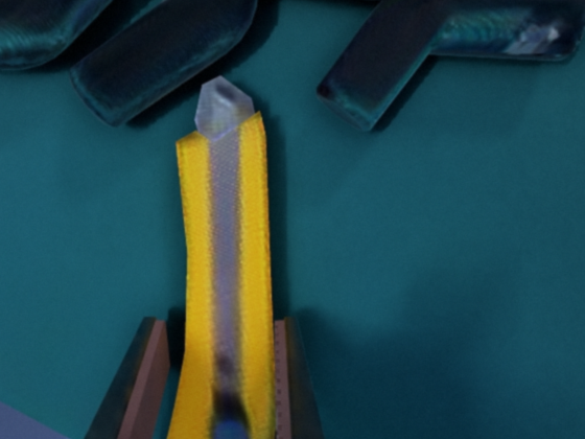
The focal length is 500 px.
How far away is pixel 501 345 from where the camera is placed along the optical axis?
0.588 ft

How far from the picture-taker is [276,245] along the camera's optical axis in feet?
0.573

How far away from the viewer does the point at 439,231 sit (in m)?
0.178

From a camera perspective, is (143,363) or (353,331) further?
(353,331)

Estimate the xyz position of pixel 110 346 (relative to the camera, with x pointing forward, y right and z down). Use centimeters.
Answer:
(17.1, -6.4, 4.4)

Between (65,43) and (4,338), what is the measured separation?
0.102 meters

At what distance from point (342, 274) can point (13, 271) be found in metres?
0.114

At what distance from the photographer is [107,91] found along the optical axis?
14.9 cm

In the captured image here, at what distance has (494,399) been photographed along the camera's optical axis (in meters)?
0.179

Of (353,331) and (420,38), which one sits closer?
(420,38)

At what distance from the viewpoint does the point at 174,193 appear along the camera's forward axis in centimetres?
17.2

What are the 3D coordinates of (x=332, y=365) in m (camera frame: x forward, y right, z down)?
(0.176, 0.014, 0.051)

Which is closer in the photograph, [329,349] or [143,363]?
[143,363]

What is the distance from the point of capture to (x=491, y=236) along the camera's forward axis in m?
0.179

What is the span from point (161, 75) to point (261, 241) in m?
0.060

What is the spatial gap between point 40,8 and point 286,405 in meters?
0.133

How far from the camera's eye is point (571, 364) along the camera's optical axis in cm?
18.1
